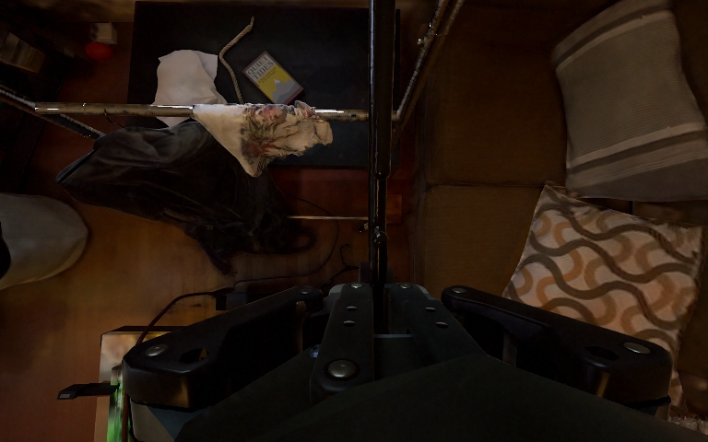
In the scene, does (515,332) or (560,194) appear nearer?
(515,332)

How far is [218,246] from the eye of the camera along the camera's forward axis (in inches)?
53.60

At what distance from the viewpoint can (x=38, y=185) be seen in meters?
1.404

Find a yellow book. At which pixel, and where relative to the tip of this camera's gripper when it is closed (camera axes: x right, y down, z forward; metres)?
(261, 78), offset (-0.313, -0.497, 0.818)

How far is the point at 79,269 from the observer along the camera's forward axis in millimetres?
1376

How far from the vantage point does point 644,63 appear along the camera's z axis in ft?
2.628

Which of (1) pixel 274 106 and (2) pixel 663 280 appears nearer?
(1) pixel 274 106

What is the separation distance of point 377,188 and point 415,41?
1660mm

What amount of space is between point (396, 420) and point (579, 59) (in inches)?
50.12

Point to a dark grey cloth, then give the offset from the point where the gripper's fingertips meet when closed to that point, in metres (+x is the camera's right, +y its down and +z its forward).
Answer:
(152,181), offset (-0.554, -0.138, 0.648)

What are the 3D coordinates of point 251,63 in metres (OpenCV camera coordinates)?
(-0.337, -0.515, 0.980)

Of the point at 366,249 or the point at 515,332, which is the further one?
the point at 366,249

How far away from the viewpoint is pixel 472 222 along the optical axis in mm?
967

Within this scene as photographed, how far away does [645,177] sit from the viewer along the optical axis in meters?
0.785

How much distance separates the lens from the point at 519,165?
38.64 inches

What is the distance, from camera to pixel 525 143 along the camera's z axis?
997 millimetres

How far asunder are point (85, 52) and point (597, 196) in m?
2.184

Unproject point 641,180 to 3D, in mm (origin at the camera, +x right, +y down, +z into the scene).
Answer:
(761, -109, 792)

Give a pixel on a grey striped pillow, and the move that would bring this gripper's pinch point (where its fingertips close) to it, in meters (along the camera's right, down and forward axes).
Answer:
(623, 124), offset (0.736, -0.299, 0.669)

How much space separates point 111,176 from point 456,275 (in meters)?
0.976

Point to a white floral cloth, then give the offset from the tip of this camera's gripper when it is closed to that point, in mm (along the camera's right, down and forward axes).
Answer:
(280, 133), offset (-165, -217, 474)

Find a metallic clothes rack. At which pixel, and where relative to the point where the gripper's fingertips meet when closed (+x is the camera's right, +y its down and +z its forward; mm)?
[31,106], offset (-601, -243, 390)
